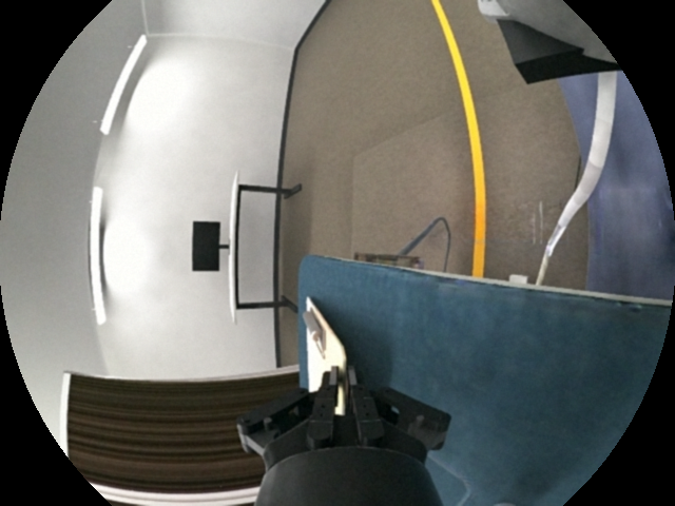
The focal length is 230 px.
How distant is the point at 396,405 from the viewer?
0.126 metres

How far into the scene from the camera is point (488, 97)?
664 mm

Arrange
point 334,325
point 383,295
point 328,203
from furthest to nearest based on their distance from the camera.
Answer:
point 328,203 → point 334,325 → point 383,295

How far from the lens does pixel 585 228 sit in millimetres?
414

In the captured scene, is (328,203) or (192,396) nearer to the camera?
(192,396)

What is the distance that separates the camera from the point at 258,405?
77.9 cm

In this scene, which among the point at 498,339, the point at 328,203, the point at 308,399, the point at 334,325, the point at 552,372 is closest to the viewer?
the point at 552,372

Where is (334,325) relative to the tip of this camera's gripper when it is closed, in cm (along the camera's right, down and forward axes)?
(-0.8, -1.1, 12.6)

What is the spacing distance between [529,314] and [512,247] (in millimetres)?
756

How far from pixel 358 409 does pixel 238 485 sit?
0.903 meters

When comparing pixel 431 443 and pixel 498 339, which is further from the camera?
pixel 498 339

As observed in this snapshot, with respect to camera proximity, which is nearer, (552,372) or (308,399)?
(552,372)

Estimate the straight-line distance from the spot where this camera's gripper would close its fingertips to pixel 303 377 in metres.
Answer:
0.295

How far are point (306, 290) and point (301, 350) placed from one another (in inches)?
5.26

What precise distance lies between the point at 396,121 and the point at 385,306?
1.294 meters

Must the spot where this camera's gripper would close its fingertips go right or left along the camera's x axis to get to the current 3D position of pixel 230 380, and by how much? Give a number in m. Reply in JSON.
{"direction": "left", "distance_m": 0.460}

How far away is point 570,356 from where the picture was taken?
0.072 m

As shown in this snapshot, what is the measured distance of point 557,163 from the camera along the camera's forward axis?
1.574 ft

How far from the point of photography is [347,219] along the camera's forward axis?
65.37 inches

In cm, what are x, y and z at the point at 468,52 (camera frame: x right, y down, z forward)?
(61.6, -94.3, 67.9)

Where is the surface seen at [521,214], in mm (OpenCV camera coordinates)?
(637, -133, 625)

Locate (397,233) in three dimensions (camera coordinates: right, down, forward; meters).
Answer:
(0.316, -0.104, 1.210)

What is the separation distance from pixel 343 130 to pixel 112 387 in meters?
2.199

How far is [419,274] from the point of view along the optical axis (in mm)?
189

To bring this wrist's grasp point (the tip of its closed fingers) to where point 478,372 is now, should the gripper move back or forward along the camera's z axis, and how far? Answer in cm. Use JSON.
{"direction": "back", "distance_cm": 5.9}

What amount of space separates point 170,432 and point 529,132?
67.79 inches

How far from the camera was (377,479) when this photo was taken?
4.7 cm
